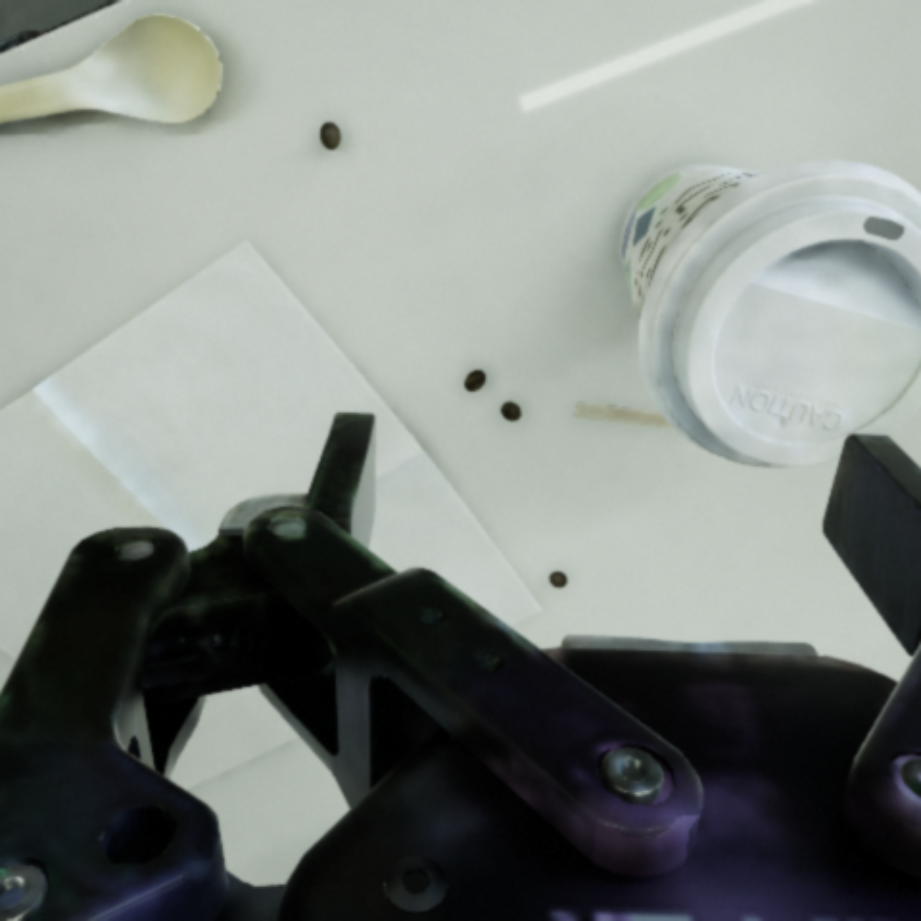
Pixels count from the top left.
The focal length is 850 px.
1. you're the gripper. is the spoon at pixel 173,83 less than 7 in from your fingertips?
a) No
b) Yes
a
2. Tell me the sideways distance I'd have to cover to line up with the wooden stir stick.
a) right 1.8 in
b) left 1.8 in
a
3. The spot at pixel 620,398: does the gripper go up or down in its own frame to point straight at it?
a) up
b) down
b
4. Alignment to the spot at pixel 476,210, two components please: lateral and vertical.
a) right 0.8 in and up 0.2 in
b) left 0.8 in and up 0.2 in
b
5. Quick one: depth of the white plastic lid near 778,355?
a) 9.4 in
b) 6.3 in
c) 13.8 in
a
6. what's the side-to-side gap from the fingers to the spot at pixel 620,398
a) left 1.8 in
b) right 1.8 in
b
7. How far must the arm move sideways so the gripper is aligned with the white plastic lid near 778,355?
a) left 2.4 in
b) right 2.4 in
b
